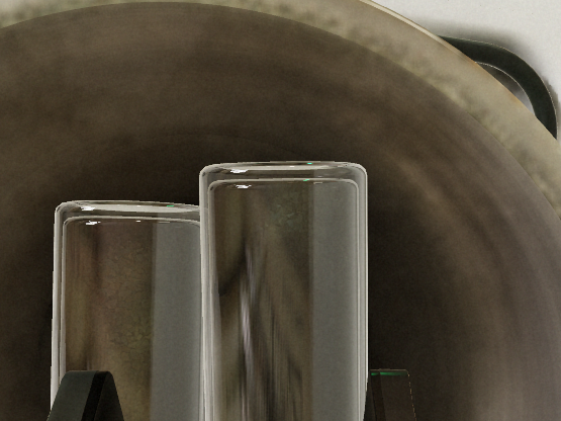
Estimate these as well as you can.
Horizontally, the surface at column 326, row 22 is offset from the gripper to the right.
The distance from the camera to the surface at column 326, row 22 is 4.6 inches.
